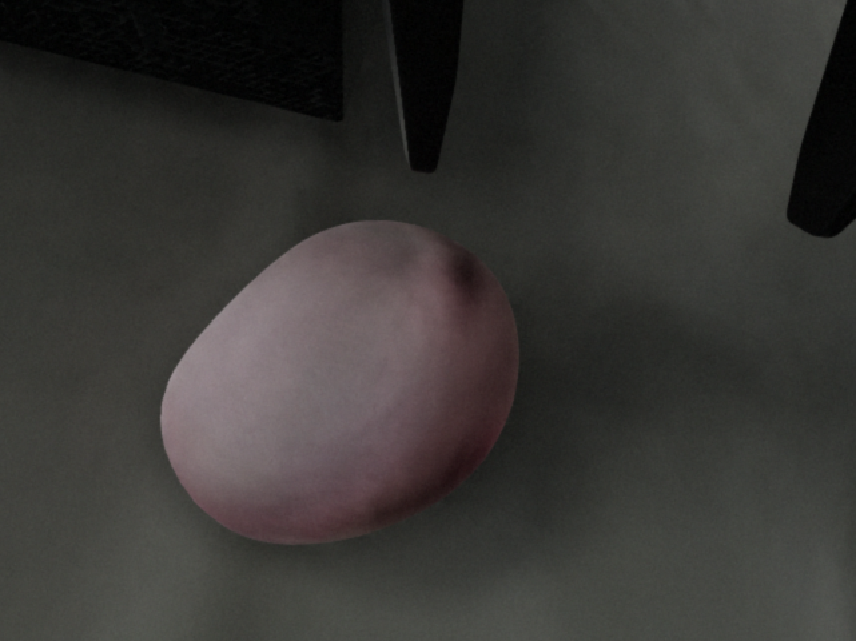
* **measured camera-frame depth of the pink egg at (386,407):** 8cm
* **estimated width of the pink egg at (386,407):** 6cm
